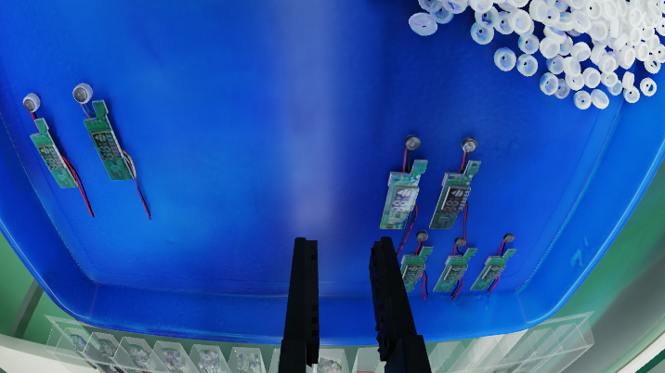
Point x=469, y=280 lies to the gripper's right.
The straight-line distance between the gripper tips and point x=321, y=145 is 1.7 inches.
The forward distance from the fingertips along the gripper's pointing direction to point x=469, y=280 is 1.3 inches.
